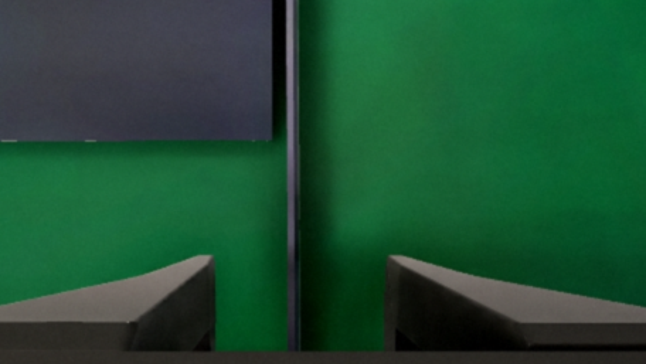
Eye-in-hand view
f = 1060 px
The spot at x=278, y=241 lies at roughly 191 mm from the camera.
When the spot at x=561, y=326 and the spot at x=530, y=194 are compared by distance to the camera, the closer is the spot at x=561, y=326.
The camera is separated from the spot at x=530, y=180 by 194 mm.
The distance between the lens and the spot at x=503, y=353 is 90 mm.
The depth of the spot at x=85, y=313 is 98 mm.
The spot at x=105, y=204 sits 190 mm from the camera.
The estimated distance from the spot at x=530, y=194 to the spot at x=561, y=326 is 102 mm.
